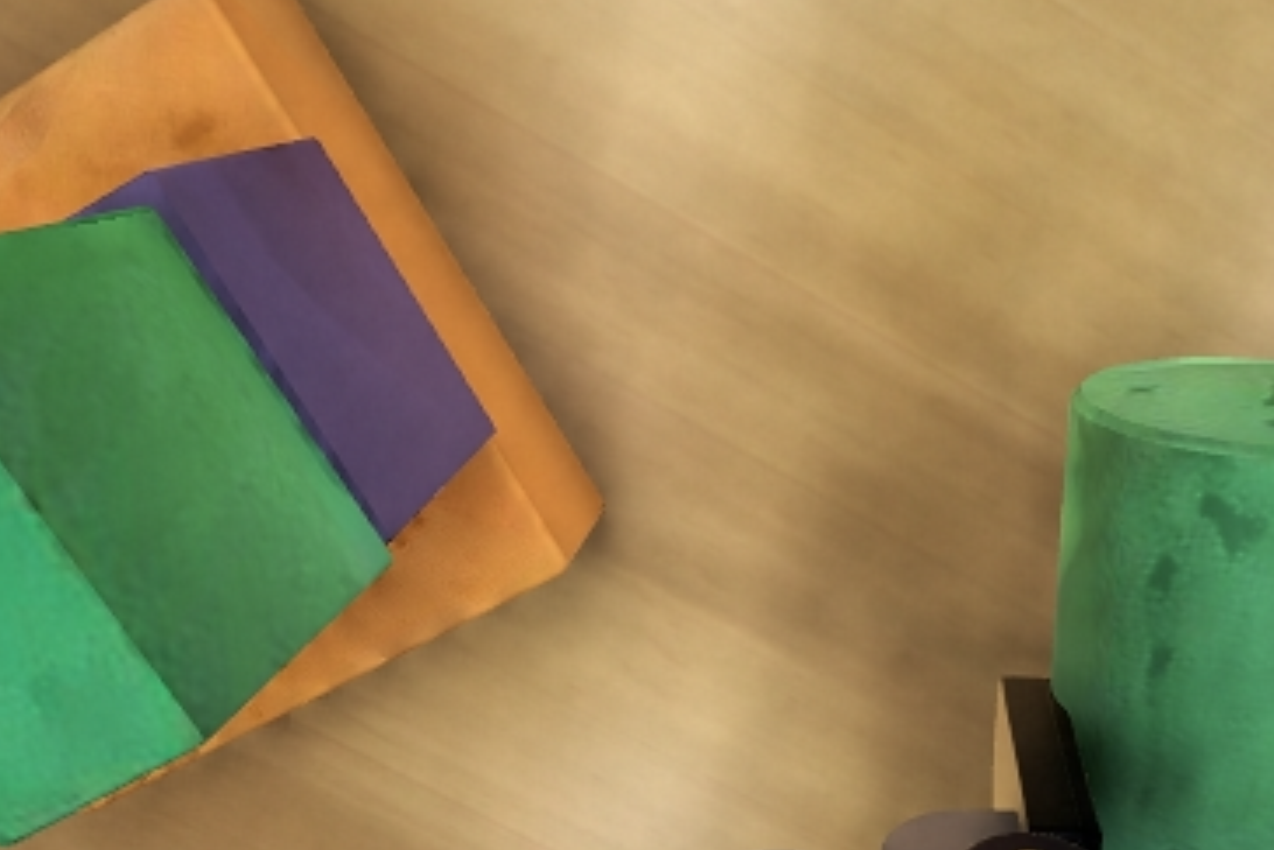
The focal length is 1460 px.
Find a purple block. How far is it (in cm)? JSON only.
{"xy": [344, 306], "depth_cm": 14.2}
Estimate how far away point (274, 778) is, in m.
0.207
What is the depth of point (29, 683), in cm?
9.5
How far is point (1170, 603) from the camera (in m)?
0.132
